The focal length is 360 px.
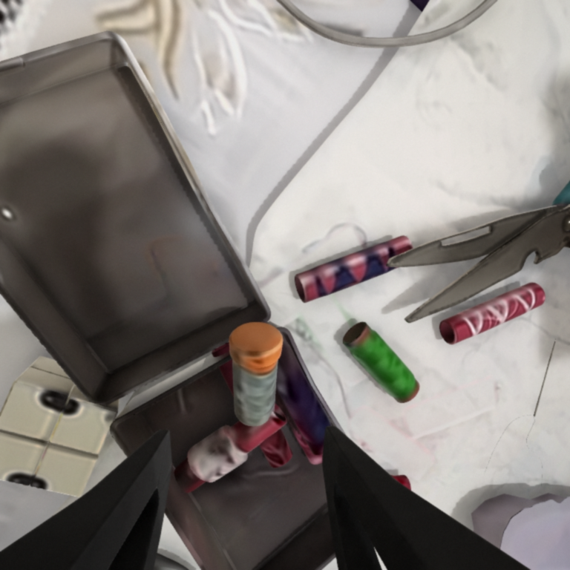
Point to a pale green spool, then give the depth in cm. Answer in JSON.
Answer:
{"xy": [259, 349], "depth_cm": 13.1}

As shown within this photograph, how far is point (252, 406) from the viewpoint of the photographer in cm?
14.6

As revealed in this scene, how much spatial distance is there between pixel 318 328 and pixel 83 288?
4.33 inches

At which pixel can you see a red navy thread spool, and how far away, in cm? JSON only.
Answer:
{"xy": [355, 274], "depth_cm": 17.1}

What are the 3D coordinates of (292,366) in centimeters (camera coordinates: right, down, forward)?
(0.3, 3.4, 15.2)

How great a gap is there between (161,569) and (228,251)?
16.2 cm

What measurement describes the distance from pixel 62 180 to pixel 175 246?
0.048 meters

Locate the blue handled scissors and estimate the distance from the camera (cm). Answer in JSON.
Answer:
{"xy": [508, 236], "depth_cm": 17.9}

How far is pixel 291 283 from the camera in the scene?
0.591ft

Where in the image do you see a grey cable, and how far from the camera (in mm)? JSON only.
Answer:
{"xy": [448, 29], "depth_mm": 154}

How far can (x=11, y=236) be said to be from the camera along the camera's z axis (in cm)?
13.9

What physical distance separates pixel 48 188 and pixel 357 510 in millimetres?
150

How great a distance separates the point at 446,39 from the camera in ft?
0.533

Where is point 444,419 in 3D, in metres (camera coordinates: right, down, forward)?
(0.097, 0.081, 0.220)

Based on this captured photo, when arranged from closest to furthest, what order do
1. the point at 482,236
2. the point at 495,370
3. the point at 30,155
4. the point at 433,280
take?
the point at 30,155 → the point at 482,236 → the point at 433,280 → the point at 495,370

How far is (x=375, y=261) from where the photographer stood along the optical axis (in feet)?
0.562

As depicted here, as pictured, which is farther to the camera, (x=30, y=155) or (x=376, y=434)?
(x=376, y=434)

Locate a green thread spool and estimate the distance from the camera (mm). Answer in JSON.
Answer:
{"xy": [383, 362], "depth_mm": 182}

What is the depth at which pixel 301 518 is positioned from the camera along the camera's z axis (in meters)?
0.174

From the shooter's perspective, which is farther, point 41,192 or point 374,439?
point 374,439

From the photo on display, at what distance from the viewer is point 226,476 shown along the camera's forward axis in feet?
0.550

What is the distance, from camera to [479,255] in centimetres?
17.8
